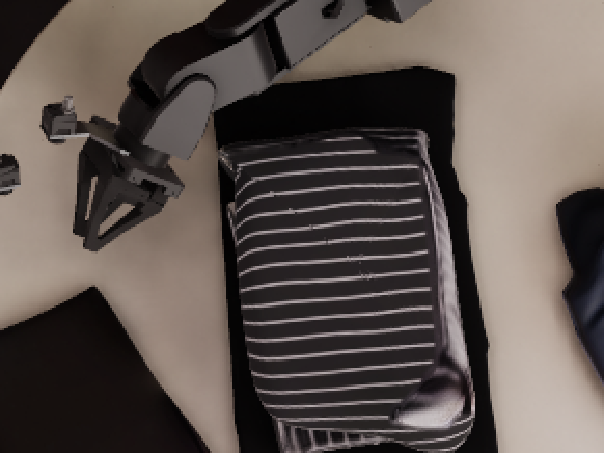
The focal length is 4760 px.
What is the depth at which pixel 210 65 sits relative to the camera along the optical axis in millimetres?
4285

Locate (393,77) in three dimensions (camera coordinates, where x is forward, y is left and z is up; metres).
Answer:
(4.508, -0.086, 0.140)

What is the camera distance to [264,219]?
14.354 feet

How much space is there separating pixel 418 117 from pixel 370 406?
328 mm

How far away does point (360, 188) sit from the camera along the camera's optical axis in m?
4.390

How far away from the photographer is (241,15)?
429.6 centimetres

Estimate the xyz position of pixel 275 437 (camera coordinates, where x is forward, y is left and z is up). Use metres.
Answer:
(4.367, 0.025, -0.193)

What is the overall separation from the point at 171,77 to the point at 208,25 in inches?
2.41

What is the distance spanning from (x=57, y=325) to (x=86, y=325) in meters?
0.027

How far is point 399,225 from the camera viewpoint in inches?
172.34

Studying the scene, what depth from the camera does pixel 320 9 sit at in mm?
4333

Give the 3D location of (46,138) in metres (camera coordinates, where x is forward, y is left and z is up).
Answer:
(4.292, 0.230, 0.080)

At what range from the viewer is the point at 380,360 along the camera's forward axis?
432.2 cm

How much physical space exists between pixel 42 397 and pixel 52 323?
0.075 meters

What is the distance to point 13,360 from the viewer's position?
14.353 feet

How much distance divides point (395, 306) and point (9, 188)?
1.213 ft

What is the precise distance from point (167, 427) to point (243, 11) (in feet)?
1.271

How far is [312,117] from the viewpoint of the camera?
14.731 ft
